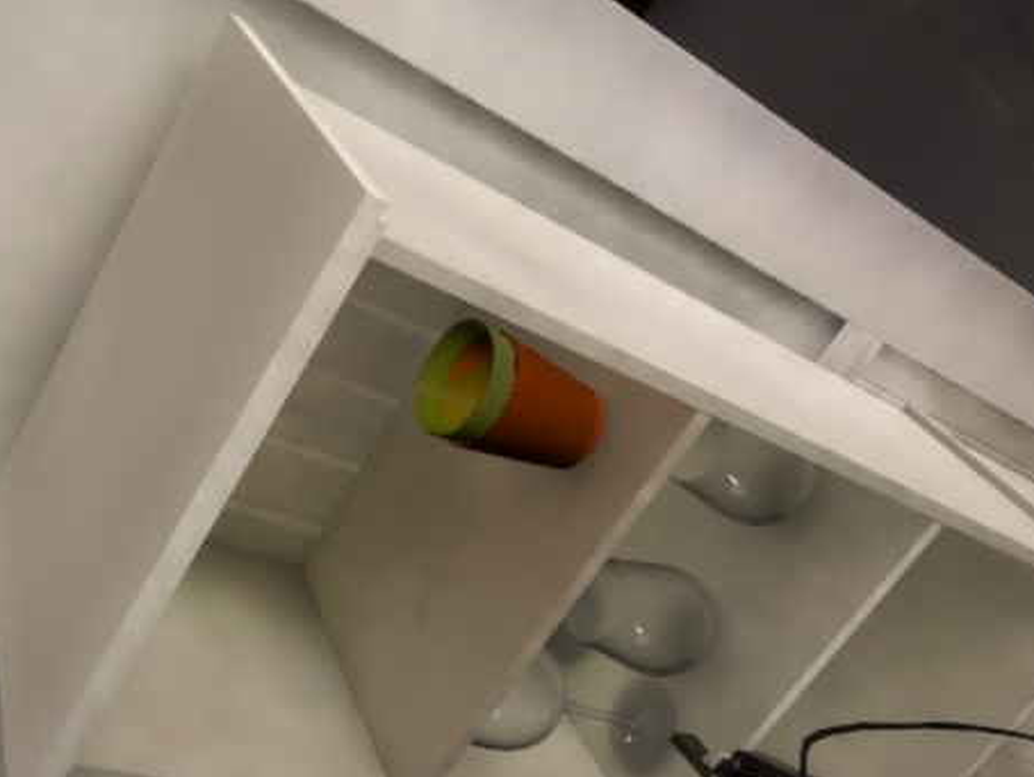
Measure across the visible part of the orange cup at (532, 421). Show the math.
Physical span ~ 6.4 cm
Edges: (516, 459), (557, 365)
Span in pixels = sqrt((557 - 516)**2 + (459 - 365)**2) = 103 px
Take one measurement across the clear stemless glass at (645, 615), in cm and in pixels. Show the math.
Physical span ~ 8.6 cm
Edges: (621, 662), (671, 566)
Span in pixels = sqrt((671 - 621)**2 + (662 - 566)**2) = 108 px
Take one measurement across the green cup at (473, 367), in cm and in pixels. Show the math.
Physical span ~ 7.7 cm
Edges: (439, 437), (493, 328)
Span in pixels = sqrt((493 - 439)**2 + (437 - 328)**2) = 122 px
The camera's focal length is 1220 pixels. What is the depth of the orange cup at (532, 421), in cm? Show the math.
Depth = focal length * physical span / span in pixels = 1220 * 6.4 / 103 = 75.8 cm
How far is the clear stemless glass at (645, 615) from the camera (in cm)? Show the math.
Depth = focal length * physical span / span in pixels = 1220 * 8.6 / 108 = 97.1 cm
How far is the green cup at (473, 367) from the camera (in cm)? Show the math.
Depth = focal length * physical span / span in pixels = 1220 * 7.7 / 122 = 77.0 cm
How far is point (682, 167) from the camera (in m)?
0.977
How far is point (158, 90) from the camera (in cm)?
81.7
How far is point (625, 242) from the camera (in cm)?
101.9
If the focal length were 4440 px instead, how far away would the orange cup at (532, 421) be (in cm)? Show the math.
Depth = focal length * physical span / span in pixels = 4440 * 6.4 / 103 = 275.9 cm
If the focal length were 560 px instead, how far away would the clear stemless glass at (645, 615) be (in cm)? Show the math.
Depth = focal length * physical span / span in pixels = 560 * 8.6 / 108 = 44.6 cm
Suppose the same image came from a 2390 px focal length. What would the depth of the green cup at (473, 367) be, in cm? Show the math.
Depth = focal length * physical span / span in pixels = 2390 * 7.7 / 122 = 150.8 cm
